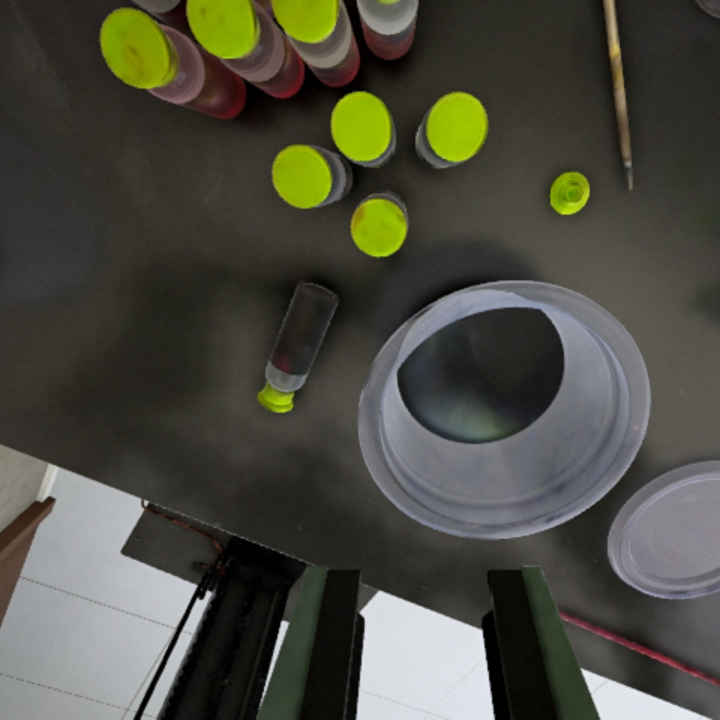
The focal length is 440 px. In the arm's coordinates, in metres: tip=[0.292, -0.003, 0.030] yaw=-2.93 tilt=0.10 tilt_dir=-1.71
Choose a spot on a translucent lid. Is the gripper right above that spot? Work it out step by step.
Translucent lid: at (656, 540)
Spot straight below the gripper: (410, 393)
Gap right in the image ≈ 0.144 m
Gap up in the image ≈ -0.104 m
Image right, in the arm's axes = (cos(yaw), sin(yaw)) = (cos(-2.93), sin(-2.93)) = (-0.978, -0.210)
Image up, in the arm's axes = (-sin(yaw), cos(yaw)) = (0.210, -0.978)
Move = gap right × image right + gap up × image up = 0.144 × (-0.978, -0.210) + (-0.104) × (0.210, -0.978) = (-0.163, 0.071) m
Target = tip + move = (0.292, -0.003) + (-0.163, 0.071) = (0.129, 0.068) m
Distance to move = √((-0.163)² + 0.071²) = 0.178 m
Lined up (within 0.02 m)? 0.178 ≥ 0.02, so no
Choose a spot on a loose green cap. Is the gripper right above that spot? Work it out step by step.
Loose green cap: at (564, 200)
Spot straight below the gripper: (410, 393)
Gap right in the image ≈ 0.062 m
Gap up in the image ≈ 0.085 m
Image right, in the arm's axes = (cos(yaw), sin(yaw)) = (cos(-2.93), sin(-2.93)) = (-0.978, -0.210)
Image up, in the arm's axes = (-sin(yaw), cos(yaw)) = (0.210, -0.978)
Move = gap right × image right + gap up × image up = 0.062 × (-0.978, -0.210) + 0.085 × (0.210, -0.978) = (-0.043, -0.096) m
Target = tip + move = (0.292, -0.003) + (-0.043, -0.096) = (0.249, -0.099) m
Distance to move = √((-0.043)² + (-0.096)²) = 0.105 m
Lined up (within 0.02 m)? 0.105 ≥ 0.02, so no
